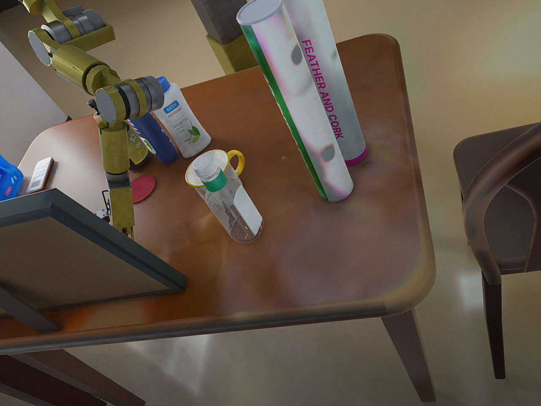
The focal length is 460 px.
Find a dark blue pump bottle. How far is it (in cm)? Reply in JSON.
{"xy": [162, 141], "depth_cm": 113.6}
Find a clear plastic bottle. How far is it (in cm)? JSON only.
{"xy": [223, 193], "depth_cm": 81.5}
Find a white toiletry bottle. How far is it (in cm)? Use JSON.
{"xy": [194, 133], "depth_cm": 112.5}
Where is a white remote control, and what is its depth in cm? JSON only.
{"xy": [40, 169], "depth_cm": 137.0}
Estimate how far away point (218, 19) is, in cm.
132.9
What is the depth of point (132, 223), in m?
0.904
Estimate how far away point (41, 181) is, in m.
1.323
